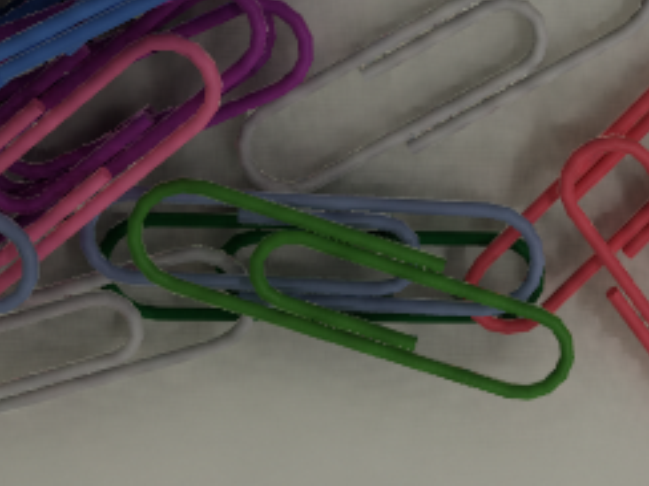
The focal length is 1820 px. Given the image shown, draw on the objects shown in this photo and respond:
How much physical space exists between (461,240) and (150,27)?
0.026 metres

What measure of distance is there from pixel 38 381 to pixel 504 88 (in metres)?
0.039

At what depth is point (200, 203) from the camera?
0.403 feet

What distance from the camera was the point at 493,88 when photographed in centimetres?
12.1

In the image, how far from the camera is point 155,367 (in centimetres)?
12.9

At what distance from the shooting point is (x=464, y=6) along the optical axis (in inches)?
4.70

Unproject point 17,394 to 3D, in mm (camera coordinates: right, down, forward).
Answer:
(-22, 11, 132)

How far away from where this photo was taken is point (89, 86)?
0.117m

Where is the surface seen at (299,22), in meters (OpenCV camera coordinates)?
(-0.002, -0.014, 0.119)

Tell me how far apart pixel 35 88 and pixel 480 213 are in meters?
0.030

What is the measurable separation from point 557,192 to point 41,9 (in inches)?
1.40

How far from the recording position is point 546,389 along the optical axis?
0.123 m

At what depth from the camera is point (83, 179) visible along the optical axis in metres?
0.124

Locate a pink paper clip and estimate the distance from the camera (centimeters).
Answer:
(62, 110), 11.8 centimeters

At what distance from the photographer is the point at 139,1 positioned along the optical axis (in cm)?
10.9
